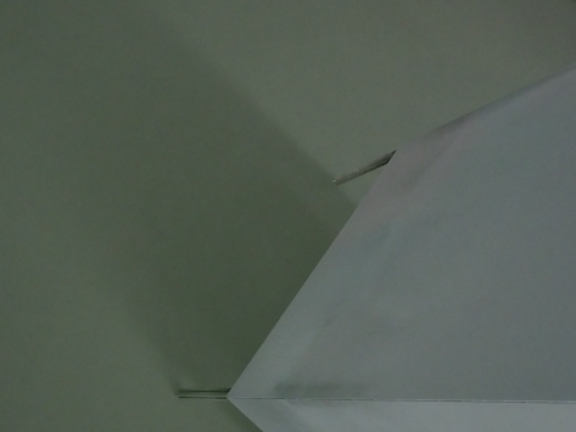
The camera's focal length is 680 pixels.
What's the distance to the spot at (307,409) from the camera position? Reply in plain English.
Roughly 1.79 meters from the viewpoint.

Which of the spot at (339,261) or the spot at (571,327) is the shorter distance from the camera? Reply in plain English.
The spot at (571,327) is closer to the camera.

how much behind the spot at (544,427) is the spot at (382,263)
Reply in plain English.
Around 0.82 meters, I think.

